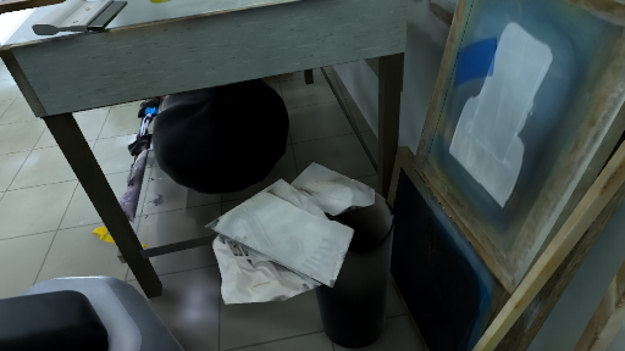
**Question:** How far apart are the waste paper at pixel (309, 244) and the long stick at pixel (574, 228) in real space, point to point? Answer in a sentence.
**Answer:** Going straight from the waste paper at pixel (309, 244) to the long stick at pixel (574, 228) covers 0.47 m.

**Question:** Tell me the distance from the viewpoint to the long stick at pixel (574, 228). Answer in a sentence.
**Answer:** From the viewpoint of this photo, the long stick at pixel (574, 228) is 0.47 m away.

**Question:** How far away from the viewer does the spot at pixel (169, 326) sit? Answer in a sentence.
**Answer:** The camera sees the spot at pixel (169, 326) at a depth of 1.21 m.

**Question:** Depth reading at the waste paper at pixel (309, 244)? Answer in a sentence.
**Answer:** The depth of the waste paper at pixel (309, 244) is 0.82 m.

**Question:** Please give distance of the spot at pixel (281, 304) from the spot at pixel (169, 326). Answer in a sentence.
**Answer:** The distance from the spot at pixel (281, 304) to the spot at pixel (169, 326) is 0.32 m.

